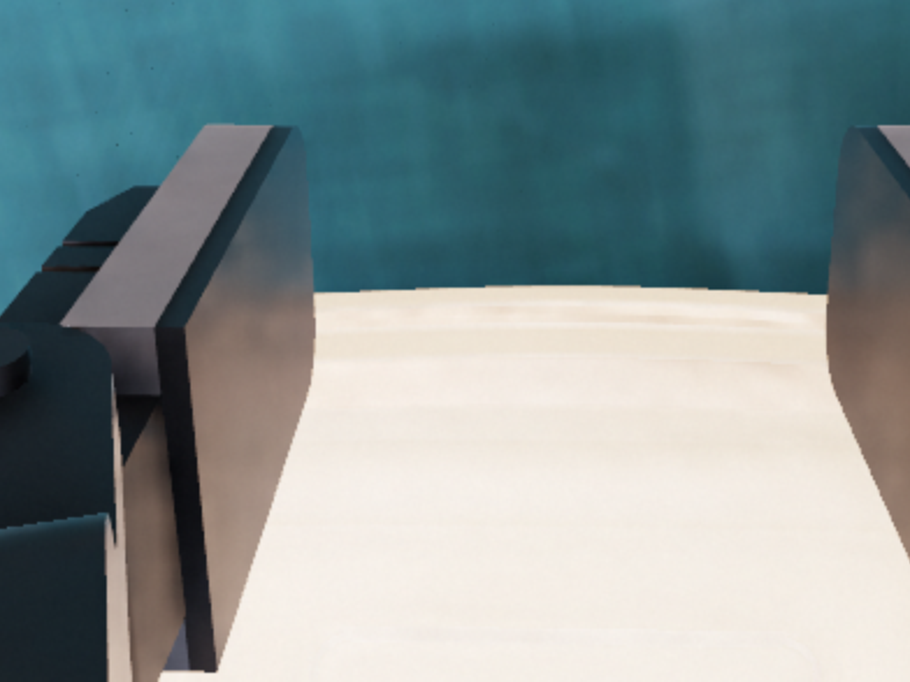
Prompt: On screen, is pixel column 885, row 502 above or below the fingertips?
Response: below

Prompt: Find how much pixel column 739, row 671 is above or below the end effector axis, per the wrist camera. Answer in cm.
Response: down by 5.7 centimeters

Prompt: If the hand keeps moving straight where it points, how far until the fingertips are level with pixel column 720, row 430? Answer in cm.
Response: ~3.1 centimeters

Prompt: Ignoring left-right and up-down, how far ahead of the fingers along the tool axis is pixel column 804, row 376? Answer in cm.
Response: ~2.4 centimeters

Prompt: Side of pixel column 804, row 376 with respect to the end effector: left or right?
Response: right

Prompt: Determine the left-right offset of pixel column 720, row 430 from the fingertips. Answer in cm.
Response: right by 1.7 centimeters

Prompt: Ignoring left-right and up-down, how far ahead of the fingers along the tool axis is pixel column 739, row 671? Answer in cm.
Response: ~2.4 centimeters

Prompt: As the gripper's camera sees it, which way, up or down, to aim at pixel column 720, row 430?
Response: down

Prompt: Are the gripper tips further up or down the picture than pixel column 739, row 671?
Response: up

